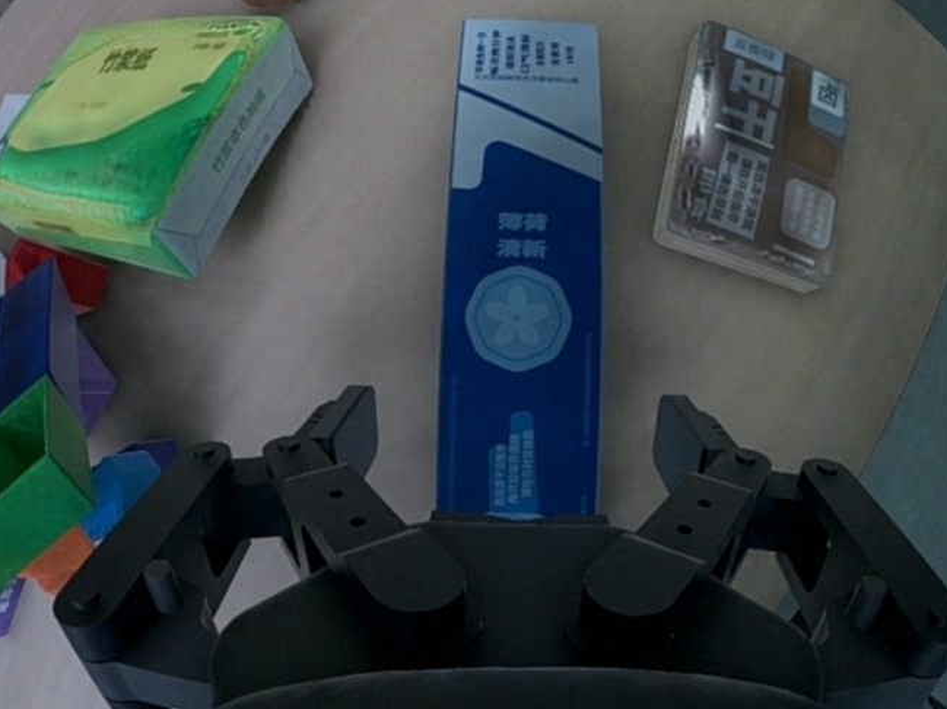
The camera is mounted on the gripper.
Q1. How far must the end effector travel sideways and vertically to aim directly at the brown package at (772, 222)?
Options: left by 11 centimetres, then down by 6 centimetres | right by 11 centimetres, then up by 6 centimetres | left by 11 centimetres, then up by 6 centimetres | right by 11 centimetres, then down by 6 centimetres
A1. right by 11 centimetres, then up by 6 centimetres

Q2. How far away along the pointing direction is the brown package at (772, 222) from the gripper fingertips?
Options: 6 centimetres | 4 centimetres
A2. 6 centimetres

Q3. How much should the claw move across and up or down to aim at the surface at (418, 448)?
Options: left by 4 centimetres, then down by 4 centimetres | right by 4 centimetres, then up by 4 centimetres | left by 4 centimetres, then up by 4 centimetres | right by 4 centimetres, then down by 4 centimetres
A3. left by 4 centimetres, then down by 4 centimetres

Q4. What's the end-effector-frame vertical offset between the gripper's line and the surface at (588, 327)? Roughly is fine.
A4. up by 2 centimetres

Q5. Which way is the surface at (588, 327), left or right of the gripper jaws?
Options: right | left
A5. right

Q6. how far ahead of the gripper tips is the surface at (418, 448) along its axis
Options: 9 centimetres | 3 centimetres | 5 centimetres | 17 centimetres
A6. 5 centimetres

